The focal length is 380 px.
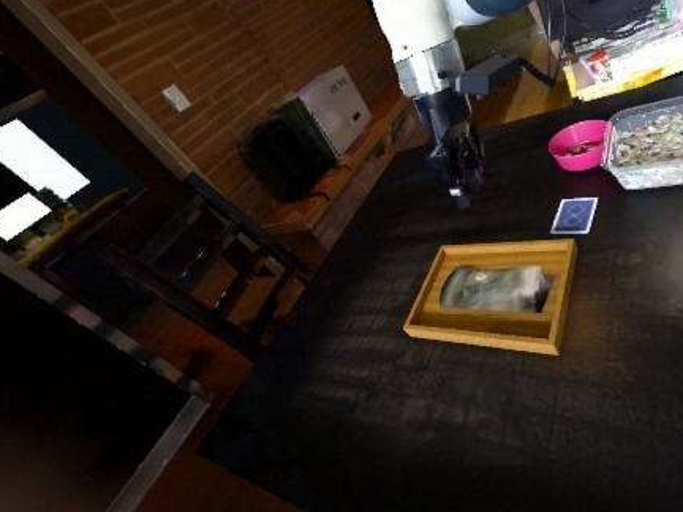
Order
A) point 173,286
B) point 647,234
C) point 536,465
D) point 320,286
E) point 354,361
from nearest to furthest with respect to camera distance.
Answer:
1. point 536,465
2. point 647,234
3. point 354,361
4. point 320,286
5. point 173,286

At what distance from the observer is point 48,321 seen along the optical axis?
73.18 inches

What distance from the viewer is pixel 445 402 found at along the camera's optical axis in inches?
20.86

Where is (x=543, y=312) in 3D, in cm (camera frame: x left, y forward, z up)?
(-29.7, 51.2, -8.2)

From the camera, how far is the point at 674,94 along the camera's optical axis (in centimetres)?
64.1

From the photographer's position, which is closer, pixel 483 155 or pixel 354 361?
pixel 483 155

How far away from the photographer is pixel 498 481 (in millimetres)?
422

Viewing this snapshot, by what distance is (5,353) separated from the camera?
1774mm

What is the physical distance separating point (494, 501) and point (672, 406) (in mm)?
219

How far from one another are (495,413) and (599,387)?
0.430 feet

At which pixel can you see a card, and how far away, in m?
(568, 210), 0.612 m

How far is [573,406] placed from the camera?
417mm

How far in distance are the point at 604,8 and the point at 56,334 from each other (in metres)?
2.452

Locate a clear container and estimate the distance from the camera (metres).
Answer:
[650,171], 0.507 metres

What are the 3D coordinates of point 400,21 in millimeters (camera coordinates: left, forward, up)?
(-77, 444, 289)

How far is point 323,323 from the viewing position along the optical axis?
0.832 meters

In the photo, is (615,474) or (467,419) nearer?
(615,474)

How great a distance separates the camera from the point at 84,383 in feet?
6.340

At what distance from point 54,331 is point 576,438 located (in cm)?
205.3
